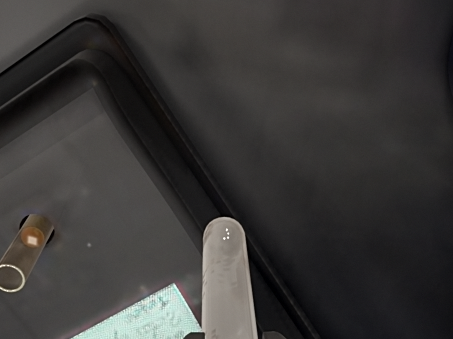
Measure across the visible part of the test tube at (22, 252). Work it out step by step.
Physical span ≈ 1.1 cm
Edges: (10, 245), (36, 261)
Span in pixels = √((36 − 10)² + (261 − 245)²) = 31 px
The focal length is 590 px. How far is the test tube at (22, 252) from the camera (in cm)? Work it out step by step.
Distance = focal length × physical span ÷ span in pixels = 590 × 1.1 ÷ 31 = 20.9 cm
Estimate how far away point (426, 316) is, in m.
0.357
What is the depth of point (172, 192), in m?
0.240
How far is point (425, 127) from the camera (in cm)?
30.3
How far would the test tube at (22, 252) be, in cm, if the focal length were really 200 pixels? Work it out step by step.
Distance = focal length × physical span ÷ span in pixels = 200 × 1.1 ÷ 31 = 7.1 cm
